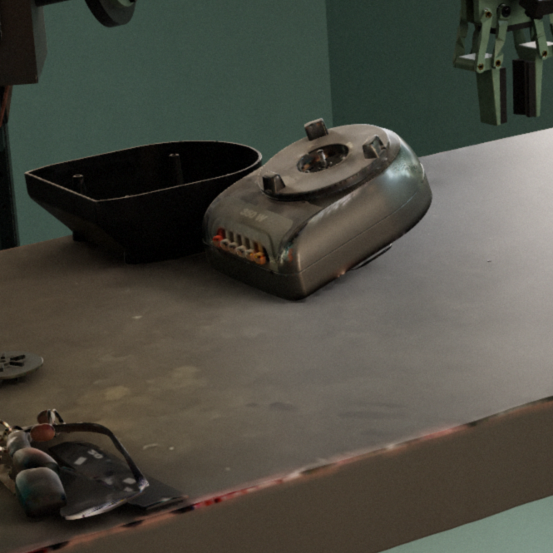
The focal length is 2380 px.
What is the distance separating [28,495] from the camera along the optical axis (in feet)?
4.78

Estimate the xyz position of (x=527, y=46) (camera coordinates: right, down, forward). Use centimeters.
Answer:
(22.2, -20.4, 210.5)

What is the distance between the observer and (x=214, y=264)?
6.358ft

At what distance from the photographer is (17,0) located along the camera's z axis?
8.256 feet

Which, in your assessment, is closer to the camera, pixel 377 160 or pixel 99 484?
pixel 99 484

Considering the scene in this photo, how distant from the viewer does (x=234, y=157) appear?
6.827ft

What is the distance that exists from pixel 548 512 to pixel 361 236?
259mm

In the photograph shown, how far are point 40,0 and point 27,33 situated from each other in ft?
0.20

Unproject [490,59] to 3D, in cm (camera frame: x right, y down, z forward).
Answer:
(18.5, -18.8, 206.6)

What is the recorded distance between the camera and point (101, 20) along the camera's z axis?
2543 mm

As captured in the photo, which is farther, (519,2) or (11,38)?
(11,38)

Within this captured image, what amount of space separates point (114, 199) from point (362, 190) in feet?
0.69

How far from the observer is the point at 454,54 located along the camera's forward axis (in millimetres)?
2075

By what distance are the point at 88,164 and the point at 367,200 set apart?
31.6 centimetres

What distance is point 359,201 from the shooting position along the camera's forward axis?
6.083ft

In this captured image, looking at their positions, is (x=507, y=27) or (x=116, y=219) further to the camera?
(x=507, y=27)

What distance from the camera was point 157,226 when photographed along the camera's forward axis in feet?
6.39
